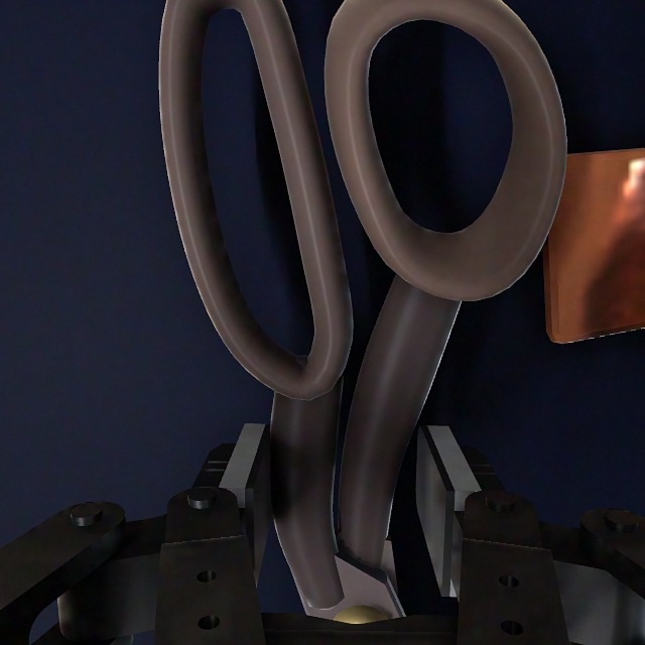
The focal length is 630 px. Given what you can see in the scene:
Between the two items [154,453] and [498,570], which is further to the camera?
[154,453]

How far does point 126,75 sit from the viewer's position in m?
0.162

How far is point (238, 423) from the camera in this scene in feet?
0.591

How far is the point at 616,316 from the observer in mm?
165

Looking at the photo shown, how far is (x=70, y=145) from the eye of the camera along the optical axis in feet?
0.543

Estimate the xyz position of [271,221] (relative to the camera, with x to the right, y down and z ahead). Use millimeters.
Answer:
(-14, -27, 169)

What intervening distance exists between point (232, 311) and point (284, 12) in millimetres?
60

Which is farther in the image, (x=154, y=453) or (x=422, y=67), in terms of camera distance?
(x=154, y=453)

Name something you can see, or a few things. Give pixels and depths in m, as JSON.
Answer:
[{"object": "brown scissors", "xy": [412, 314], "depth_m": 0.134}]

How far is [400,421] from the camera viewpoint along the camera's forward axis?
14.1cm

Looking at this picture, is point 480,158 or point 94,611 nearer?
point 94,611

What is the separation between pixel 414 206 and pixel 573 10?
6.1cm

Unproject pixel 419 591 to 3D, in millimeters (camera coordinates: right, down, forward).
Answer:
(29, 81, 190)

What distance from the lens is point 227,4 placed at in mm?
125

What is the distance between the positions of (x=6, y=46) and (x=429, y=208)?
11.6 centimetres

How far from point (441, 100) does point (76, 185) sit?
0.323ft

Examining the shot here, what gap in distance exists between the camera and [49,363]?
0.177m

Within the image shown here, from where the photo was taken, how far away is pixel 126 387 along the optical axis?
178 millimetres
